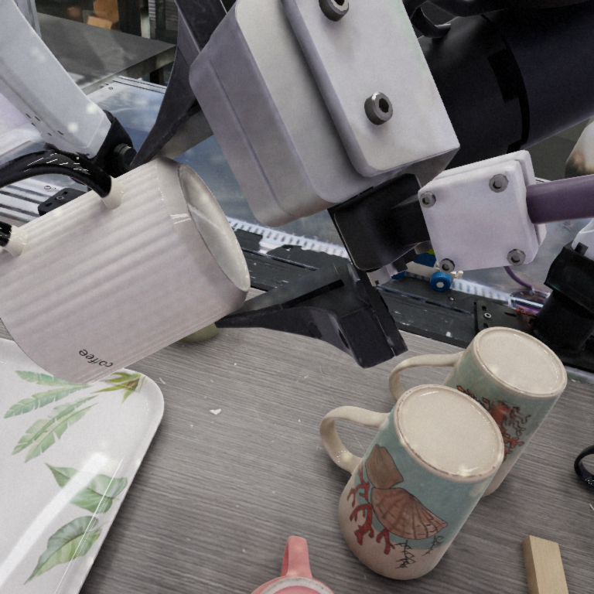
[request] What's the depth to the light wooden block located at (548, 575)? In cm, please.
[reply] 37 cm
[request] What's the distance from my viewpoint to the white mug located at (167, 285)? In cm, please.
[reply] 21 cm
[request] For this image, determine the depth of the point at (289, 142). In cm, please.
[reply] 9 cm
[request] Along the camera's viewing axis, how much farther is the point at (30, 44) than the point at (285, 13)? In cm, please.
[reply] 32 cm
